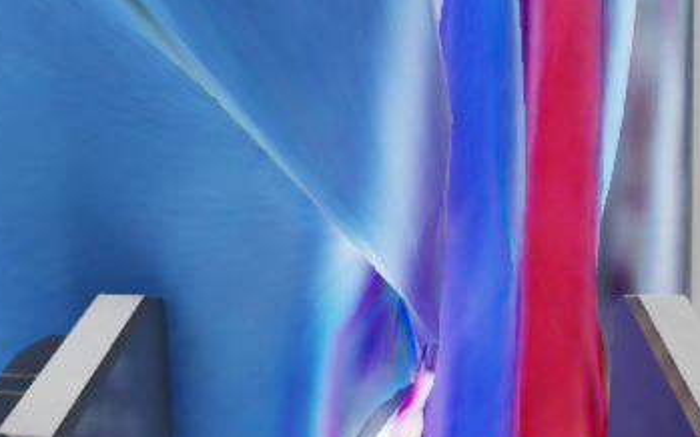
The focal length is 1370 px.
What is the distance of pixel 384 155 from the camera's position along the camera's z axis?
0.134m

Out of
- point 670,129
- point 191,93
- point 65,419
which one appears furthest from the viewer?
point 670,129

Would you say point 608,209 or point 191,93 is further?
point 608,209

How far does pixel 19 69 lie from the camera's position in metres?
0.151

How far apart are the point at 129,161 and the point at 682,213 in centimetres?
16.2

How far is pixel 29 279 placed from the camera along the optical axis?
16.0 cm

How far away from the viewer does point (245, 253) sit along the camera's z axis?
14.6cm

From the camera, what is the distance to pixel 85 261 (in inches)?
6.12

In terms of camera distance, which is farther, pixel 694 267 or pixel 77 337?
pixel 694 267

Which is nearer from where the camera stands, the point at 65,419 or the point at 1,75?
the point at 65,419

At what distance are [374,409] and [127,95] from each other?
43mm

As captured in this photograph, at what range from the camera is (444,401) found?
227 mm

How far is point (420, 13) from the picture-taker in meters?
0.128

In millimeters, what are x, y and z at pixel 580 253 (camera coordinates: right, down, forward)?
(44, 7, 262)

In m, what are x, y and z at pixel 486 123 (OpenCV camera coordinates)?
(0.021, -0.014, 0.209)

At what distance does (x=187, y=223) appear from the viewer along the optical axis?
14.9 cm

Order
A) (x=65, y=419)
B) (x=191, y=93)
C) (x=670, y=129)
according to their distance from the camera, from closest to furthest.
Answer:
(x=65, y=419) < (x=191, y=93) < (x=670, y=129)

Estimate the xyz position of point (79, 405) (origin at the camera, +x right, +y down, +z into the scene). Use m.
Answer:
(-0.024, 0.017, 0.122)

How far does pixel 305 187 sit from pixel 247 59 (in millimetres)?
14

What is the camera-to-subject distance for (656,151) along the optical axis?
0.281 m

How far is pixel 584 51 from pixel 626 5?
1.4 cm

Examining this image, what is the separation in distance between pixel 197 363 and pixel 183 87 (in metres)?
0.032
